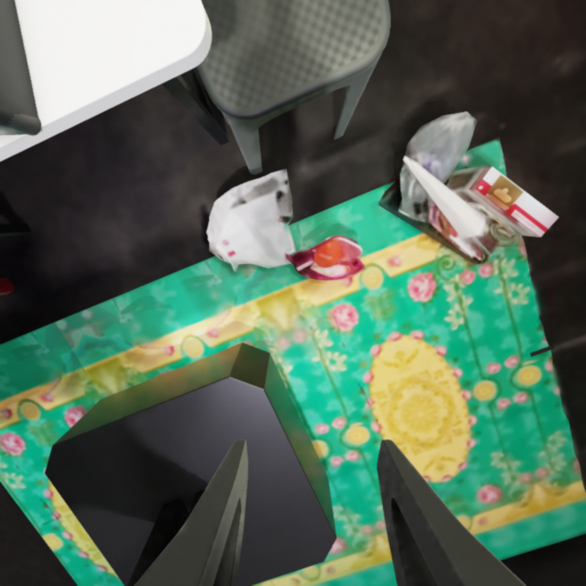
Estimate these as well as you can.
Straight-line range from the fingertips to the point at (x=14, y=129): 10.3 inches.
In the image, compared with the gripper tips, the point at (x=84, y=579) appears lower.
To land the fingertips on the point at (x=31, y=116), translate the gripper 7.0 inches to the left, 3.8 inches up and 6.9 inches forward.
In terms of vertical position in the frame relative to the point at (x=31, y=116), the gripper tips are further down.
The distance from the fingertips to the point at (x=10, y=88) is 10.6 inches.
